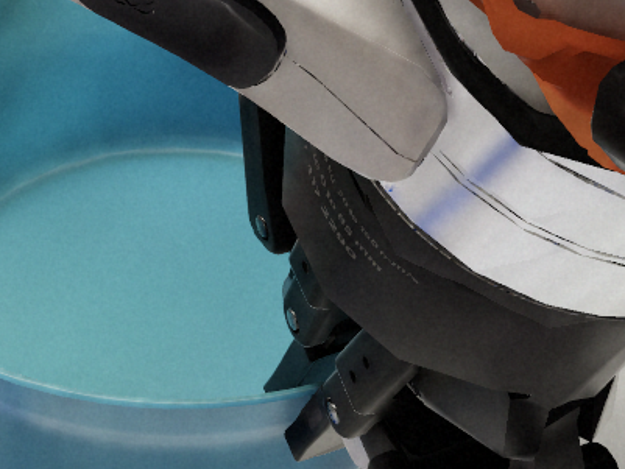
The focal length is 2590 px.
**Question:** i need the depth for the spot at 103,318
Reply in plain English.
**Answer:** Depth: 624 mm.

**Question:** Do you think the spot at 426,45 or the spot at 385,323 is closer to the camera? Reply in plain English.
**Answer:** The closer one is the spot at 426,45.

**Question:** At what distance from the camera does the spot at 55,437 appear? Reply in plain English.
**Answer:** About 554 mm from the camera.

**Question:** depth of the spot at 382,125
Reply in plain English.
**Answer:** Close to 348 mm.

